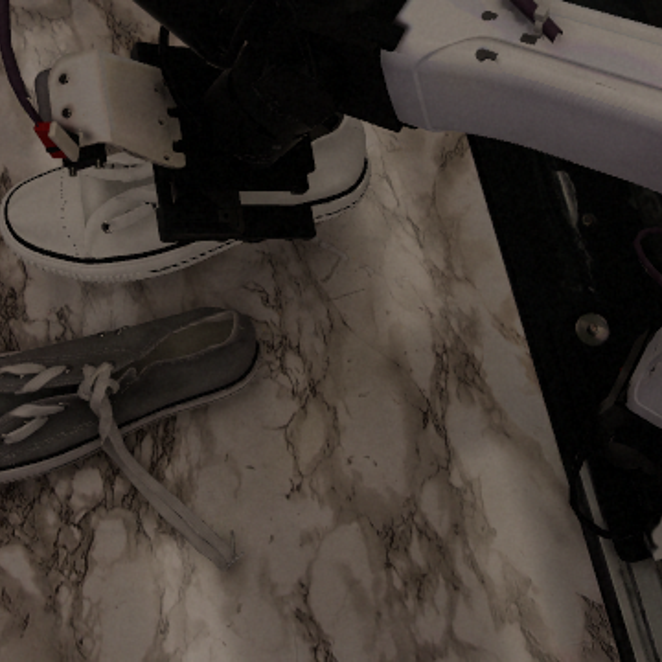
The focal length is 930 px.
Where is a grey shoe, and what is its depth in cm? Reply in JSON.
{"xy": [173, 355], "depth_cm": 70.2}
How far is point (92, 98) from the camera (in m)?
0.509
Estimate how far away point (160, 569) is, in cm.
68.1
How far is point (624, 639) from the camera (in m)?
0.741
